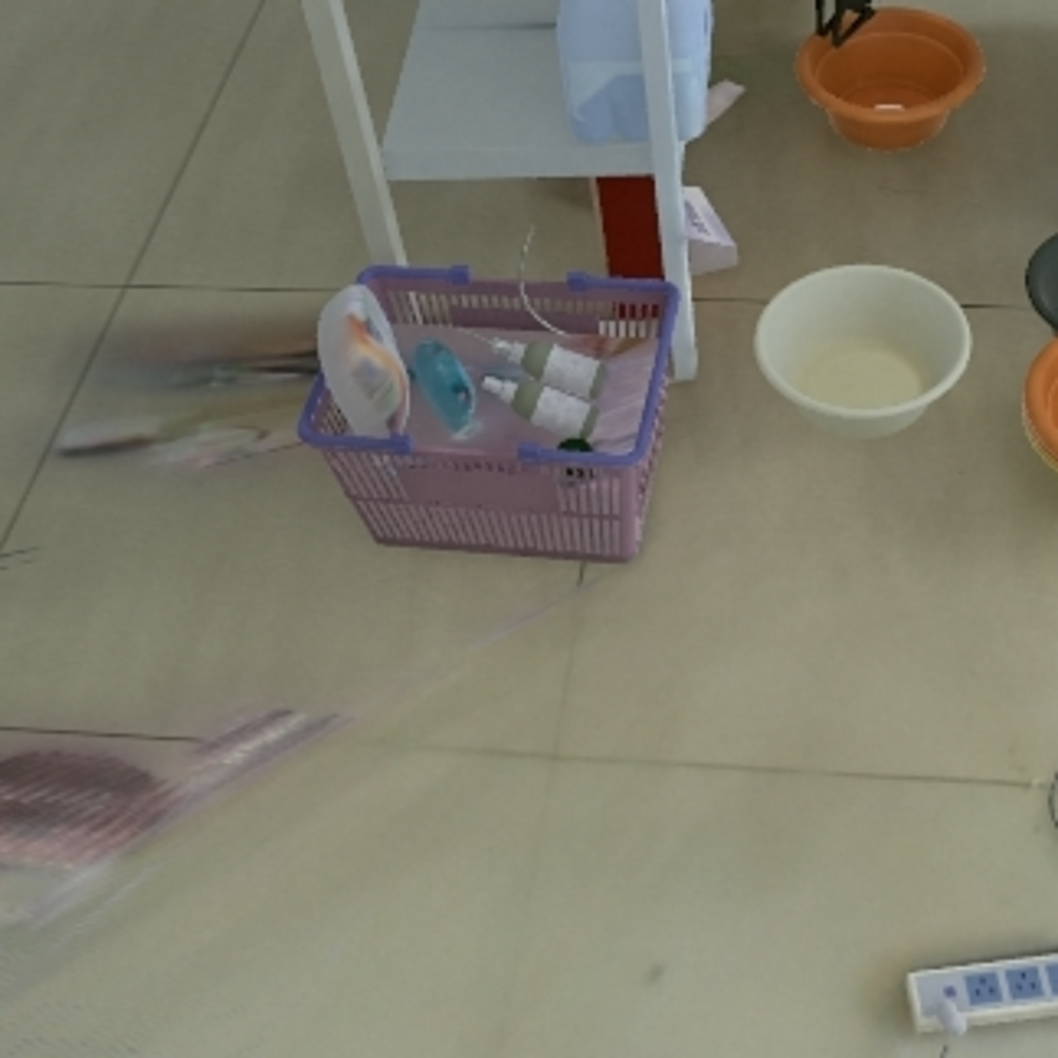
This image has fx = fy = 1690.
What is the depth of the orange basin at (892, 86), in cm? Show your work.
Actual size ≈ 26.3 cm
Edges: (832, 125), (941, 16)
Apparent size = √((941 − 832)² + (125 − 16)²) = 154 px
Depth = focal length × actual size / apparent size = 1690 × 26.3 / 154 = 288.6 cm
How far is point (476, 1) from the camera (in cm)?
241.5
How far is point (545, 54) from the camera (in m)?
2.317
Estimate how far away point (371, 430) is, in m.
2.054
